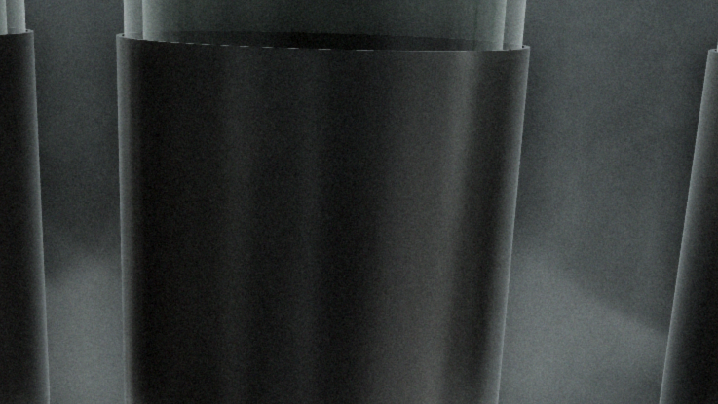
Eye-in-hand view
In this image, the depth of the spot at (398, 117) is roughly 10.2cm.
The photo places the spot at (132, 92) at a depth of 11.2cm.
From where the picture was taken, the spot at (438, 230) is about 10.8cm away.
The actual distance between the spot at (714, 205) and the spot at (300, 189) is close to 5.4cm.
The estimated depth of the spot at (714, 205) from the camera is 12.0cm.
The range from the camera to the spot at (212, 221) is 10.5cm.
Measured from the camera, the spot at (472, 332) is 11.5cm away.
